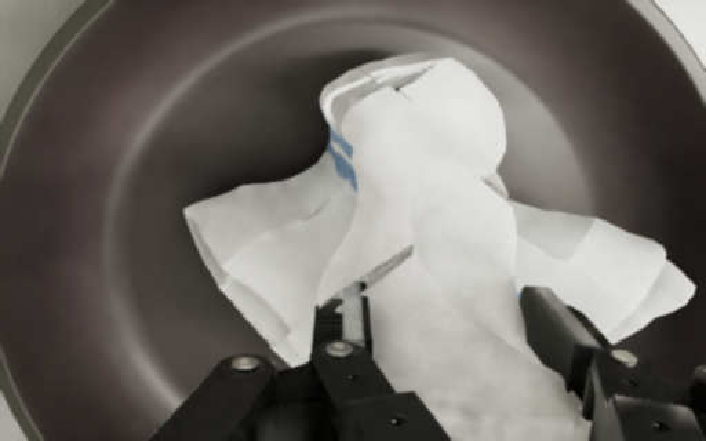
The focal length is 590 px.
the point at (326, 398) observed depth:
10.8 centimeters
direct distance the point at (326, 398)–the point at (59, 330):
20.6 centimeters
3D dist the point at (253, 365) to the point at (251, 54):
18.1 centimeters
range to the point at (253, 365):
11.2 centimeters
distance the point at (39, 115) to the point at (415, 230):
14.9 centimeters
